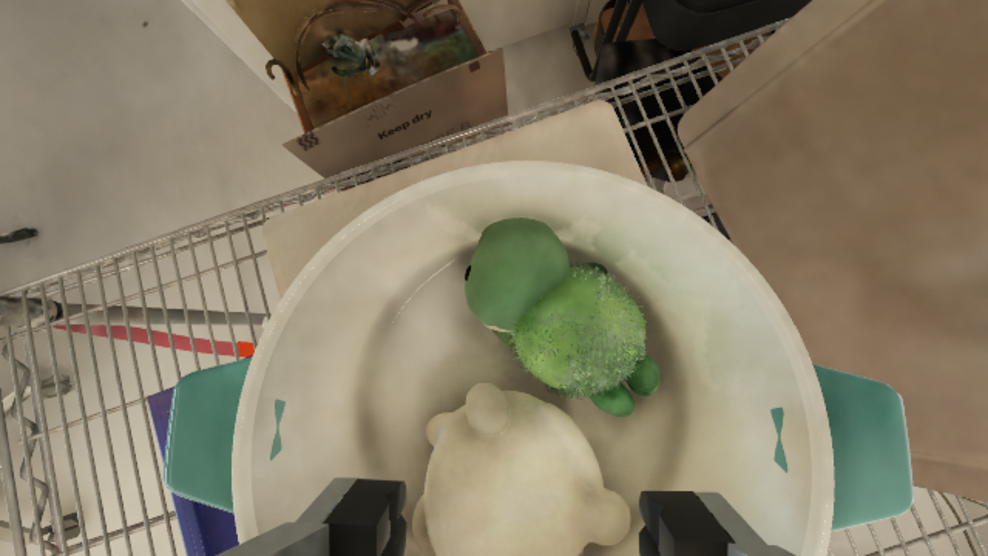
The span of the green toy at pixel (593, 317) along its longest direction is 8 centimeters.
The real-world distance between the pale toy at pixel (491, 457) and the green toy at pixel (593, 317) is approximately 5 centimeters.
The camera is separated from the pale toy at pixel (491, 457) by 11 centimeters.
